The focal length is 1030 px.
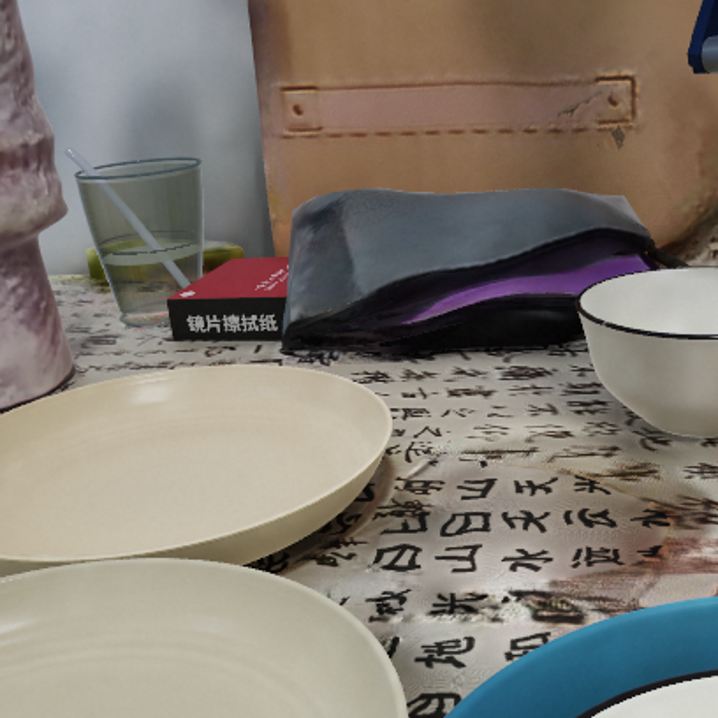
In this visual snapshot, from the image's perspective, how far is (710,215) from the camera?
28.08 inches

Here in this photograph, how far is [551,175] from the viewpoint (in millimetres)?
721

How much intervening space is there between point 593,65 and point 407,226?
19.4 cm

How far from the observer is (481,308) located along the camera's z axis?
600 millimetres

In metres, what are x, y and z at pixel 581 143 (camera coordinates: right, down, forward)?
(0.156, -0.151, 0.713)

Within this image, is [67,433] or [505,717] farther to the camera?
[67,433]

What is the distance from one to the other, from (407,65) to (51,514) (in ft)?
1.361

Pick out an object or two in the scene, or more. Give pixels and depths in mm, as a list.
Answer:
- beige plate (245, 449): 485 mm
- clear glass cup (145, 234): 701 mm

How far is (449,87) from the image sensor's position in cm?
71.2

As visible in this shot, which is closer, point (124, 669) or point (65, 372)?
point (124, 669)

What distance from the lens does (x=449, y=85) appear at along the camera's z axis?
2.336 feet

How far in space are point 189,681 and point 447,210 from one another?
378mm

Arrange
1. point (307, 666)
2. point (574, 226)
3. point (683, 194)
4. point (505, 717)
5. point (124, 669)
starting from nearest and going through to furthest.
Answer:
point (505, 717) → point (307, 666) → point (124, 669) → point (574, 226) → point (683, 194)

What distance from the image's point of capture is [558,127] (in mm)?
711

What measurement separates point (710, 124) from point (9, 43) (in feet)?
1.468

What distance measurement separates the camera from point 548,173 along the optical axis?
721mm

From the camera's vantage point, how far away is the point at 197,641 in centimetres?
32.9

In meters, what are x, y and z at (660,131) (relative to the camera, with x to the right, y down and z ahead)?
(0.210, -0.158, 0.704)
